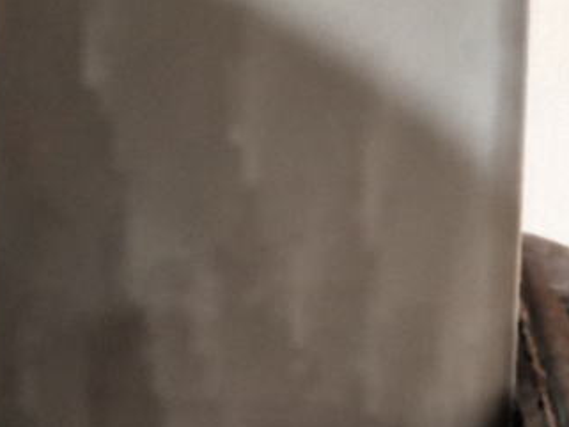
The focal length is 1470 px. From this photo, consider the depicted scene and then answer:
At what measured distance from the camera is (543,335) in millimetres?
78

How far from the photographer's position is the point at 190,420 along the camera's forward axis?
6.9cm

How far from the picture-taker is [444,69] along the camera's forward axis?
73 mm

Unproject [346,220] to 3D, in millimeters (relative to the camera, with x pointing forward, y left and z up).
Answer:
(71, -3, 0)

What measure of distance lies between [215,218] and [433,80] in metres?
0.013

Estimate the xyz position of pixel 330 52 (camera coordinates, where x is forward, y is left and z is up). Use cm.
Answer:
(7.1, -0.2, 0.8)

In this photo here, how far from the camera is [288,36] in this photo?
71mm

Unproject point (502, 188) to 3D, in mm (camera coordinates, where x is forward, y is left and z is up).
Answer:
(74, -11, 1)

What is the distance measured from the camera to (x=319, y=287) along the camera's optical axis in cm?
7.0

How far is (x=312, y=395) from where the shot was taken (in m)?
0.070

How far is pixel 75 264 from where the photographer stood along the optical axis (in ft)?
0.225

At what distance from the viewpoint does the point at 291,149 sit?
7.1 centimetres

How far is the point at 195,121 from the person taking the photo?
7.0 cm
